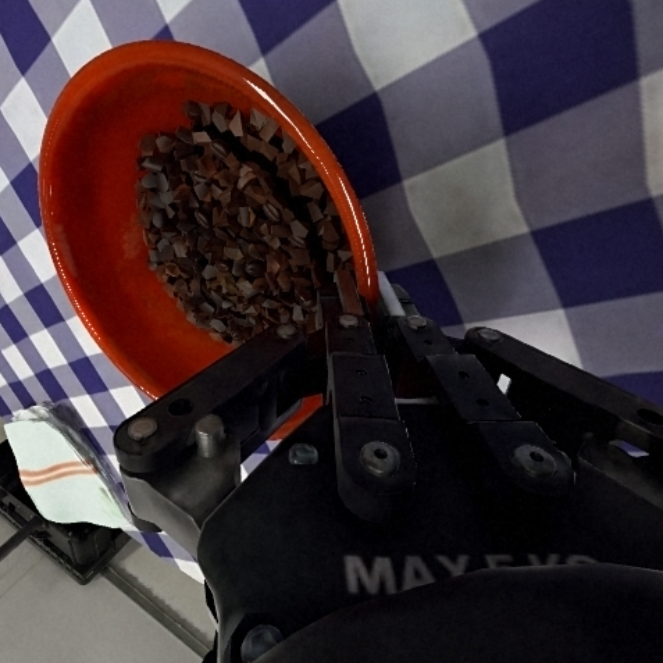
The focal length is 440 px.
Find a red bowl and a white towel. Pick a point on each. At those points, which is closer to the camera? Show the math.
Red bowl: pixel (157, 82), depth ≈ 15.8 cm
White towel: pixel (61, 460), depth ≈ 52.7 cm
Comparison: 15.8 < 52.7
Closer: red bowl
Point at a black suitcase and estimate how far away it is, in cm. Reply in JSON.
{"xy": [3, 495], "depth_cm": 117.0}
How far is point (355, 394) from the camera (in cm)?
9.1
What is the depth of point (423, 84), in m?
0.184
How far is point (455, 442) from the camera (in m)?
0.088
